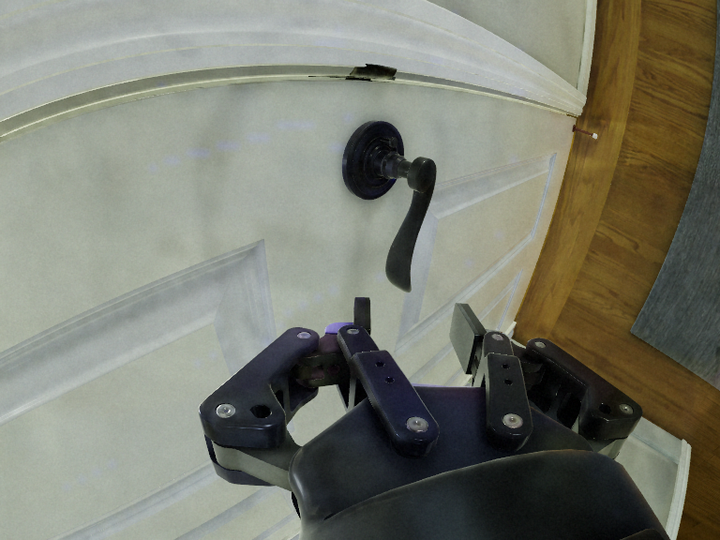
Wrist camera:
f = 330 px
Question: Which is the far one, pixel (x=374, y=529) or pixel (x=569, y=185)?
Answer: pixel (x=569, y=185)

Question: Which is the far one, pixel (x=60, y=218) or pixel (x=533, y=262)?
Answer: pixel (x=533, y=262)

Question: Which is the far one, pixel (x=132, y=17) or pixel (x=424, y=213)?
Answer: pixel (x=424, y=213)

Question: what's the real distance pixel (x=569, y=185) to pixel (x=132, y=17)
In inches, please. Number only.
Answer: 43.7

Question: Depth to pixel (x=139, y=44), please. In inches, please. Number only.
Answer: 3.8

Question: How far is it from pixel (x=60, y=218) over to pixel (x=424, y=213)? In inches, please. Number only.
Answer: 9.0

